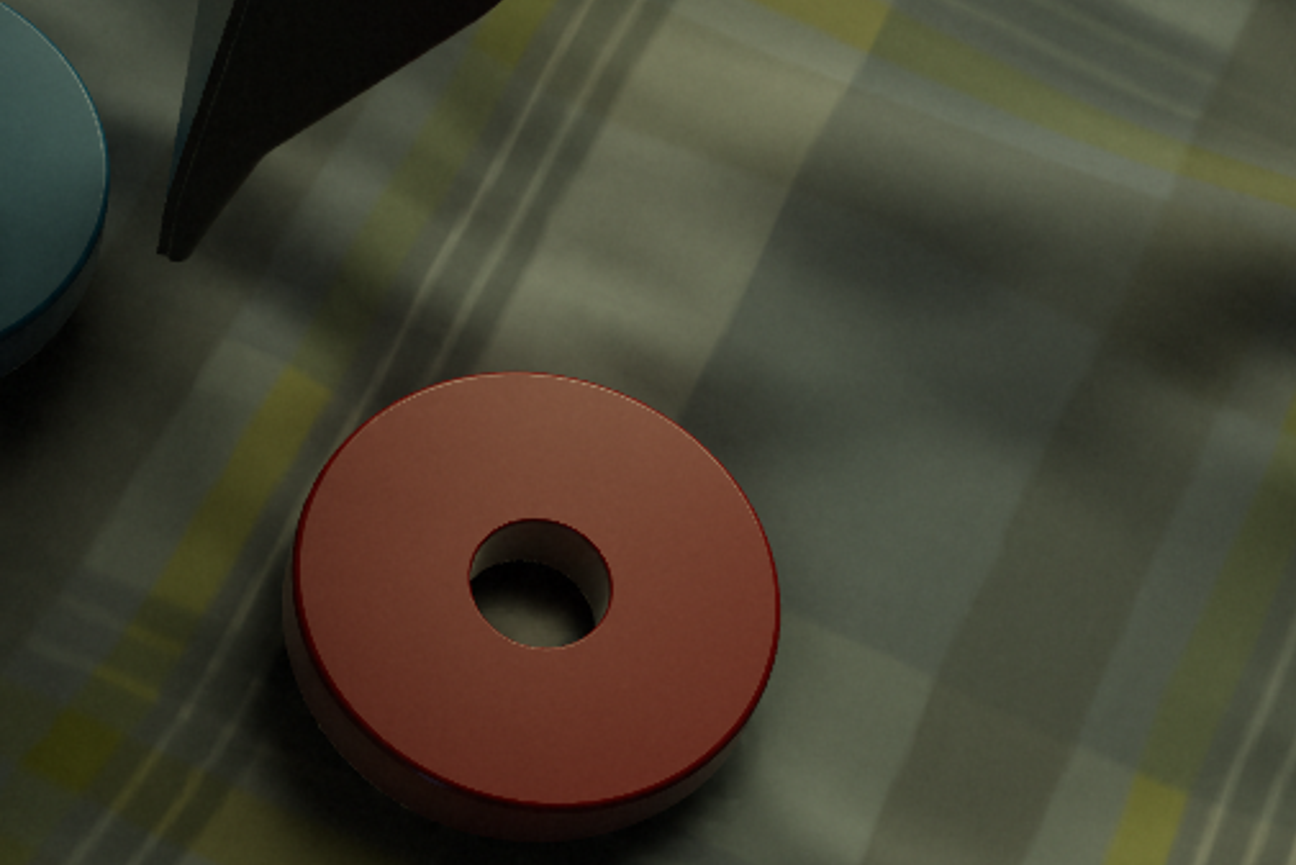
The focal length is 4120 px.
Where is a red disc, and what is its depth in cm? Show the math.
Pixel: (481, 763)
Edge pixels: (295, 529), (766, 686)
Apparent size = sqrt((766 - 295)^2 + (686 - 529)^2) = 496 px
True size ≈ 4.5 cm
Depth = focal length * true size / apparent size = 4120 * 4.5 / 496 = 37.4 cm
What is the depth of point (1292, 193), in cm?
42.0
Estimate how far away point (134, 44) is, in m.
0.399
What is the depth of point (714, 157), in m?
0.407
